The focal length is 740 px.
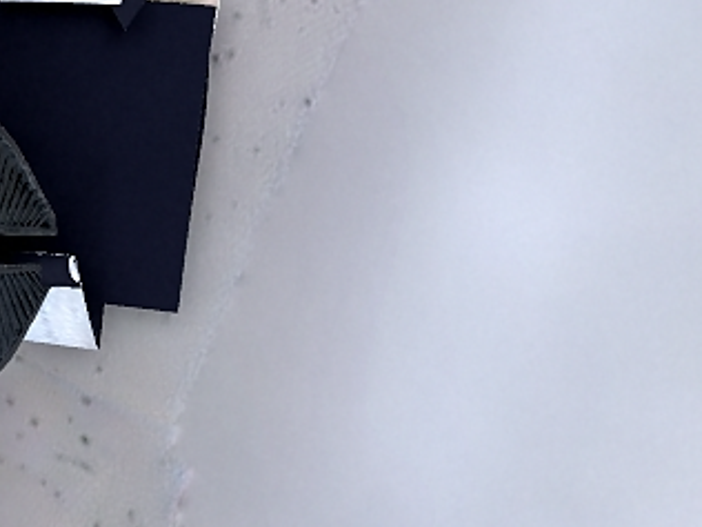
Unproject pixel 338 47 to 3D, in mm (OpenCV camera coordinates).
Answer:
(-3, -71, 238)

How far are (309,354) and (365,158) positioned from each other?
6.5 cm

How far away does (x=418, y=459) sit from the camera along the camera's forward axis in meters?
0.232

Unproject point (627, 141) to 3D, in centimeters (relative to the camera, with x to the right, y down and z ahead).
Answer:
(9.8, -4.3, 24.6)

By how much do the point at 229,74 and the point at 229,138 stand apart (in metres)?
0.022

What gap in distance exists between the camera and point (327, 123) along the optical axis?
9.28 inches

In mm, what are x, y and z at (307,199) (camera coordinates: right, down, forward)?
(-14, -20, 234)

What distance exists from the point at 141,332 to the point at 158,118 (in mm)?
67

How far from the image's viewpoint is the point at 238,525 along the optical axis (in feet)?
0.737

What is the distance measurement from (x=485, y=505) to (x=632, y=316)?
0.081 m

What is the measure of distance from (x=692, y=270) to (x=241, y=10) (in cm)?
18.0

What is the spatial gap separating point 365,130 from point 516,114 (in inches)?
2.05

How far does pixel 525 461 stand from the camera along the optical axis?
23.5cm

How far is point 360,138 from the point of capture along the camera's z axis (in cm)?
23.7

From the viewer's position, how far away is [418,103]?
239mm

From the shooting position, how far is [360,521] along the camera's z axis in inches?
9.01

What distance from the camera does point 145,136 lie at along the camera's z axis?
0.716 feet

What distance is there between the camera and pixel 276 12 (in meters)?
0.237
